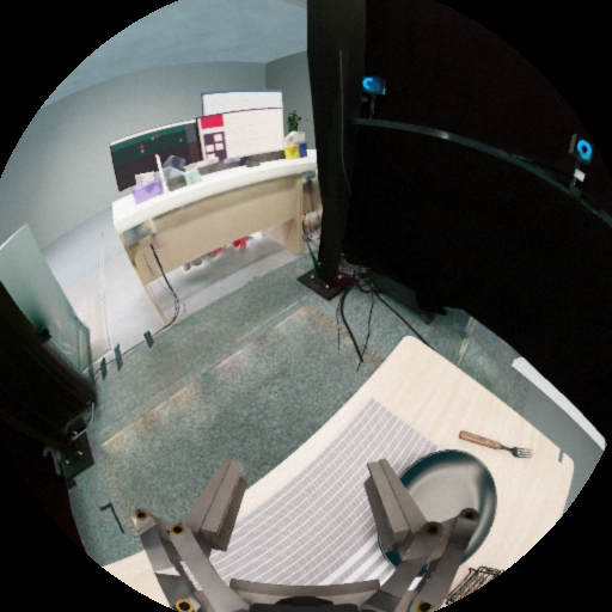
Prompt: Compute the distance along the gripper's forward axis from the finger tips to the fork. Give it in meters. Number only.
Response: 0.141

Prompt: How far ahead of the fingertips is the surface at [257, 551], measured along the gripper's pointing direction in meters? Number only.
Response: 0.043

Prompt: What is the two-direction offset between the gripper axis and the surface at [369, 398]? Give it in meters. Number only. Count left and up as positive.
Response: [-0.108, -0.056]

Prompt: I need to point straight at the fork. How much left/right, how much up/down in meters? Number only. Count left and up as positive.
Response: [-0.288, -0.126]

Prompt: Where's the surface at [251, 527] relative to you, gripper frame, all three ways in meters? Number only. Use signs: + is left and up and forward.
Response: [0.074, -0.200, 0.071]

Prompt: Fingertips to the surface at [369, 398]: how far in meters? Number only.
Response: 0.256

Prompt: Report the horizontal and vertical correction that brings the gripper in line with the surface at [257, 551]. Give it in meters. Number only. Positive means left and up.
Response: [0.065, -0.227]

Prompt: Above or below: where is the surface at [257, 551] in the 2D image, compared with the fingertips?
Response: below

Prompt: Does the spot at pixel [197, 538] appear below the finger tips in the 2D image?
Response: yes

